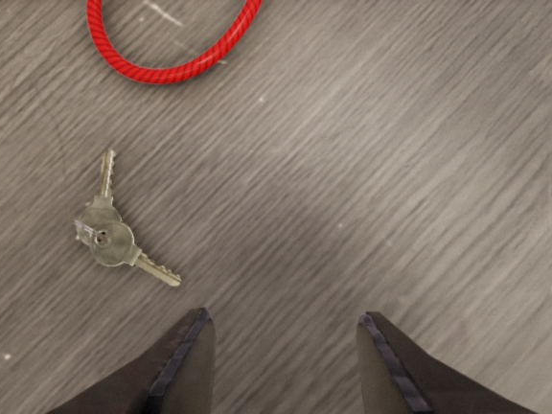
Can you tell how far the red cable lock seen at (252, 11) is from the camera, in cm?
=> Maybe 20.3 centimeters.
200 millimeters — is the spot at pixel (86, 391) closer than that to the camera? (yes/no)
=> Yes.
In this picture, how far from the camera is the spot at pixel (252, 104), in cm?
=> It's roughly 20.6 centimeters from the lens.
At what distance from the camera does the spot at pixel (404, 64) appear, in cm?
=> The depth is 20.7 centimeters.
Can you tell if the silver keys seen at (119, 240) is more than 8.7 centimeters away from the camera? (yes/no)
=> Yes.
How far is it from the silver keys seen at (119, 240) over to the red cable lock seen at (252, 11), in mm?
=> Around 91 millimeters.
